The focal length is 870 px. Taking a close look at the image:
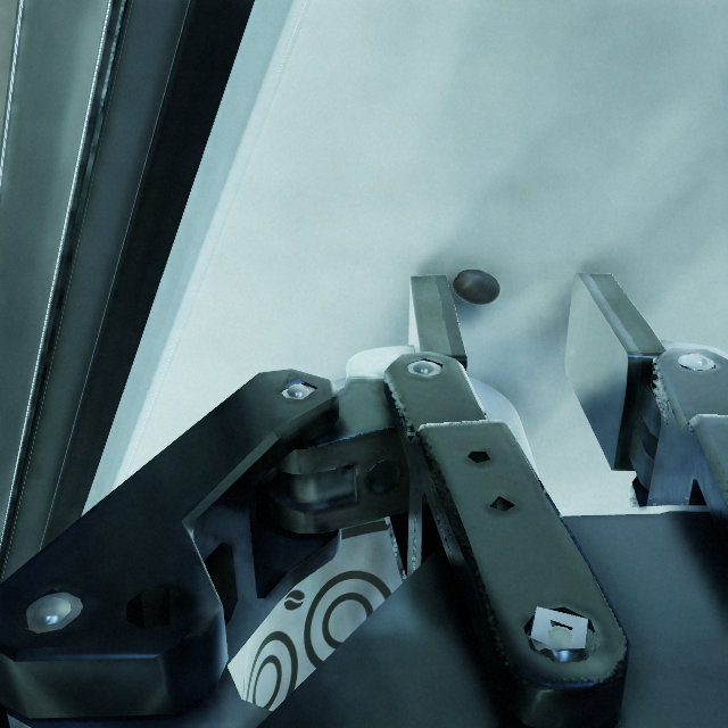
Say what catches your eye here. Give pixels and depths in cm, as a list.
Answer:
- bean (472, 286): 16.6 cm

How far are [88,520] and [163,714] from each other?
0.023 m

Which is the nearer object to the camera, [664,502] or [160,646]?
[160,646]

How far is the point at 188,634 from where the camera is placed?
0.261 ft

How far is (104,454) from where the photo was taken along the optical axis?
0.276 m

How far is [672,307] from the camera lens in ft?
0.591

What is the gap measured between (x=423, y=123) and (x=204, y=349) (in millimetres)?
70

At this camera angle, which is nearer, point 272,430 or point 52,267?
point 272,430

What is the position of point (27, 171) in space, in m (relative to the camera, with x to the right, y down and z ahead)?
(-0.081, -0.046, 0.210)

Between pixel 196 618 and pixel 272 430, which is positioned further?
pixel 272 430

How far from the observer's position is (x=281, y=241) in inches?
6.32

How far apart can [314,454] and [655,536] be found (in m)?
0.045

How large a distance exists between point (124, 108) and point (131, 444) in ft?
0.260

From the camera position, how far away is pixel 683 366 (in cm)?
12.6

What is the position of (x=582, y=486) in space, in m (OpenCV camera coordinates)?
(0.059, 0.033, 0.234)

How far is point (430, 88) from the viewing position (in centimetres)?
13.7

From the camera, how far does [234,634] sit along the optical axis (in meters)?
0.111

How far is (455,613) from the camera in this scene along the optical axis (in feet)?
0.284
